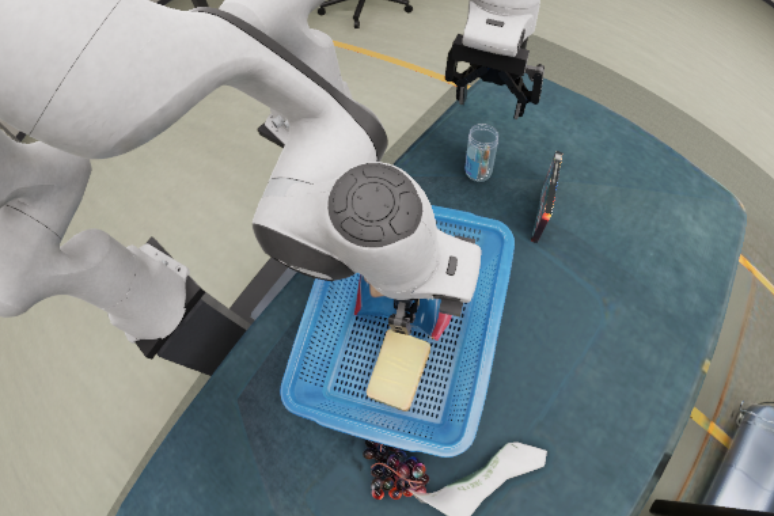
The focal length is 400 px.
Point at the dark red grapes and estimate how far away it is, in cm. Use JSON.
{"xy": [402, 482], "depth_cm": 53.5}
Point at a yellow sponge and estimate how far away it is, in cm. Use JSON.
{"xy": [406, 368], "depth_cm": 58.1}
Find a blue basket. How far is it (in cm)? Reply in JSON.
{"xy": [299, 402], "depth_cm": 51.1}
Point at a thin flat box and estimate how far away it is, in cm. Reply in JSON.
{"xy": [546, 204], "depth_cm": 57.9}
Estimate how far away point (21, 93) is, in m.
0.116
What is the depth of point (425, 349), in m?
0.590
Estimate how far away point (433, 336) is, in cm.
54.0
